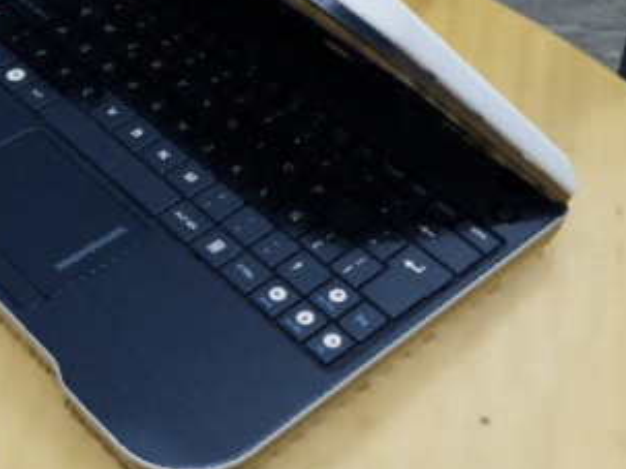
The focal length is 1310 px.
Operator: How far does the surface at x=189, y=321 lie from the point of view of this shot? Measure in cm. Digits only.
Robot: 47
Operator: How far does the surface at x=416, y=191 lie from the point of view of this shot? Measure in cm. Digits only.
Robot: 51
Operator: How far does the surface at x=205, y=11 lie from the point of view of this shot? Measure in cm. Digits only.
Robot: 59
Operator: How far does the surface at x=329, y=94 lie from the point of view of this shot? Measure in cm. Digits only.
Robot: 55
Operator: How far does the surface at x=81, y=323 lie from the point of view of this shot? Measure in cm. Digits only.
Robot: 46
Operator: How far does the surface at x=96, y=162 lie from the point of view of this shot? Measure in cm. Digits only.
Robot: 52
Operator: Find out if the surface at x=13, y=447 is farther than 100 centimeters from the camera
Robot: No
